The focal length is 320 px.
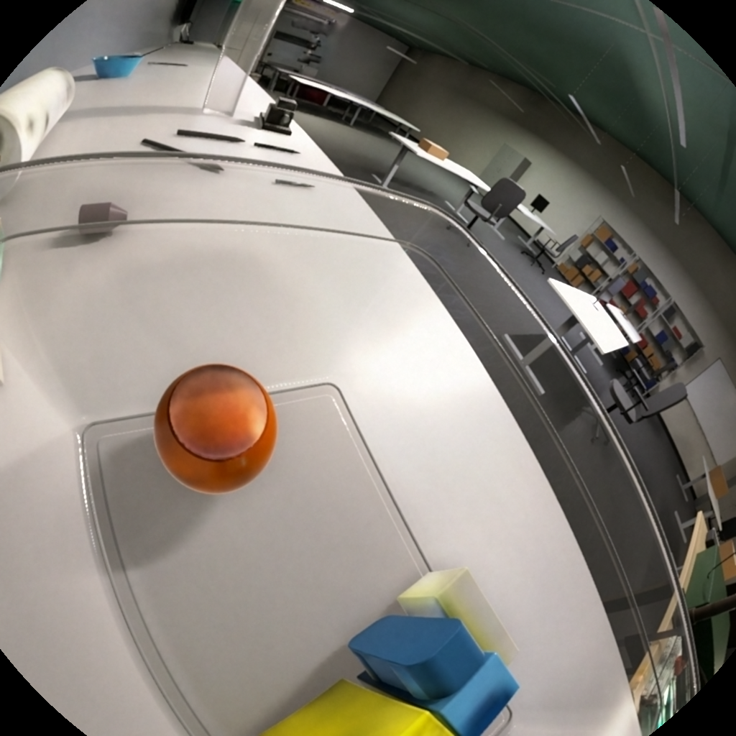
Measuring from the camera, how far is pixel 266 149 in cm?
38.8

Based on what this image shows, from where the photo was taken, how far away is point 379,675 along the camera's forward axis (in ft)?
0.279

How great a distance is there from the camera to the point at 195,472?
9.6 cm

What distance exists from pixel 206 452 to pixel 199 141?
0.450m

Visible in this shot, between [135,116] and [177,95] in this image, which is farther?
[177,95]

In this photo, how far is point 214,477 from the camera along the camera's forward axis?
0.099 m

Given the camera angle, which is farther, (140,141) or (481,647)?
(140,141)

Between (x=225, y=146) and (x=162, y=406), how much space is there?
0.423 m

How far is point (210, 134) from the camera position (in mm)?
334

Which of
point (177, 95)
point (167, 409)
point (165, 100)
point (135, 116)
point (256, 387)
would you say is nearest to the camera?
point (167, 409)

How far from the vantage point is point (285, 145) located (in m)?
0.434

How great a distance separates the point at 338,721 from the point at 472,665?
5.2 cm

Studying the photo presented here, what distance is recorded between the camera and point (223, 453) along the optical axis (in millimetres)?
99

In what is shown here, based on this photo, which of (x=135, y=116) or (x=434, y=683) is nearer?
(x=434, y=683)

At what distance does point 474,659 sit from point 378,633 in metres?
0.046

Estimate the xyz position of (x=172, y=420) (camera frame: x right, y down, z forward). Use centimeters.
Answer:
(-6.8, 1.8, 9.6)

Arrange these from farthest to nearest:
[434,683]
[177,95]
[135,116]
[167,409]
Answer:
[177,95] > [135,116] > [167,409] > [434,683]

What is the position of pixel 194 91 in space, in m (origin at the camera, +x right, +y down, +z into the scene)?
(-0.436, -0.694, 0.500)

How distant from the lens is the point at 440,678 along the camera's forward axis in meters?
0.064

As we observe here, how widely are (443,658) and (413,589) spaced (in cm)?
6.5

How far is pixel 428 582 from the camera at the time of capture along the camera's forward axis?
5.10 inches

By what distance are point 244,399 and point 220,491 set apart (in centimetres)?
3.6

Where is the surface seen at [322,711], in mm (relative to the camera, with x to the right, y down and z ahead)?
(-18, 133, 71)
